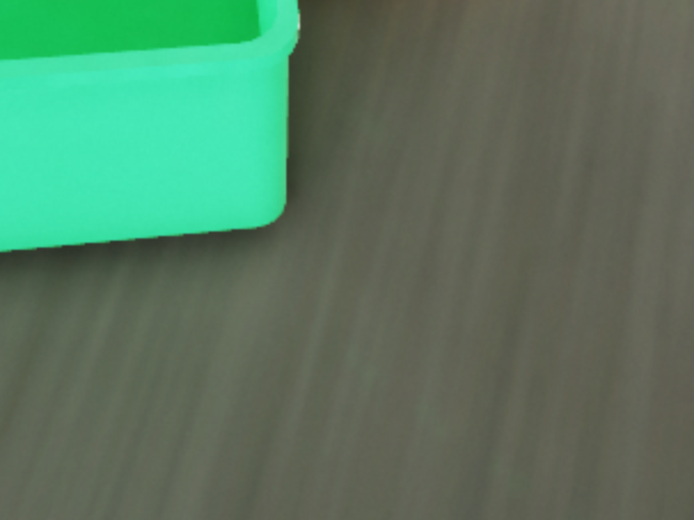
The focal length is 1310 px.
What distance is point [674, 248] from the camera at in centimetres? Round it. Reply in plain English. I'd estimate 32 centimeters.
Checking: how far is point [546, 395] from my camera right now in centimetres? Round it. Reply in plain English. The camera is 30 centimeters from point [546, 395].
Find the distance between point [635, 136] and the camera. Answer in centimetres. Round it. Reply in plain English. Estimated at 33 centimeters.
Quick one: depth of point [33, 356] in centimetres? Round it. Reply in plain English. Its depth is about 30 centimeters.
